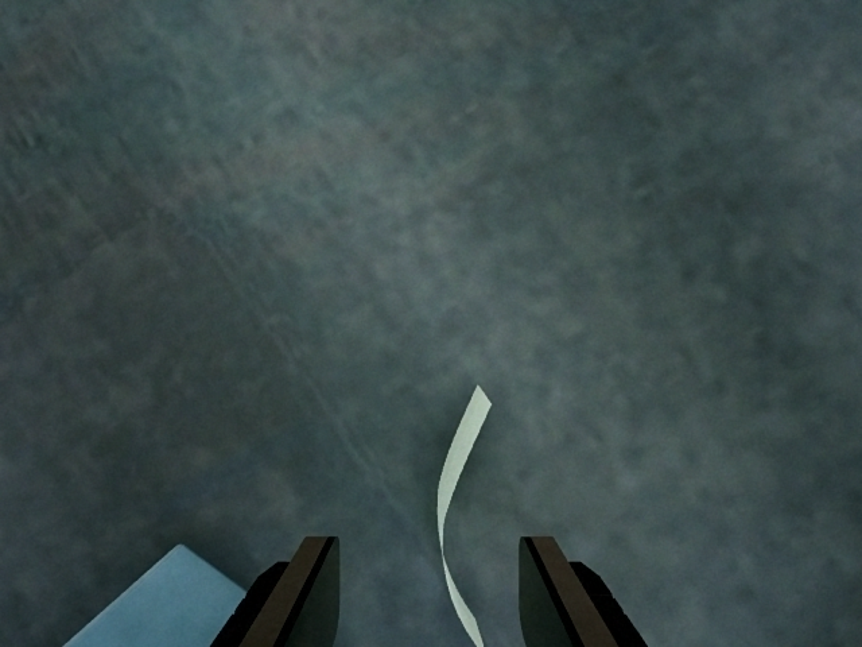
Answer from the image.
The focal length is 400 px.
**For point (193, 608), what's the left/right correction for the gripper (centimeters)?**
left by 6.3 cm

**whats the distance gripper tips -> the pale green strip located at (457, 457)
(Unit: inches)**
about 1.3 in

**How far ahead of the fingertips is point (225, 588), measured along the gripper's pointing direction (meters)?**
about 0.032 m

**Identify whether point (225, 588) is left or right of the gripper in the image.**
left

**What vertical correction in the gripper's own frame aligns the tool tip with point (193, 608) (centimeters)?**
down by 1.9 cm

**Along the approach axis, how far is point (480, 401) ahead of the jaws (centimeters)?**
about 2.8 cm

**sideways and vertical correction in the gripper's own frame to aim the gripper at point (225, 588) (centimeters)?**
left by 6.0 cm, down by 2.1 cm

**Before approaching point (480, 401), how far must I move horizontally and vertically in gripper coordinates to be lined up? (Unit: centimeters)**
right by 1.4 cm, up by 3.5 cm

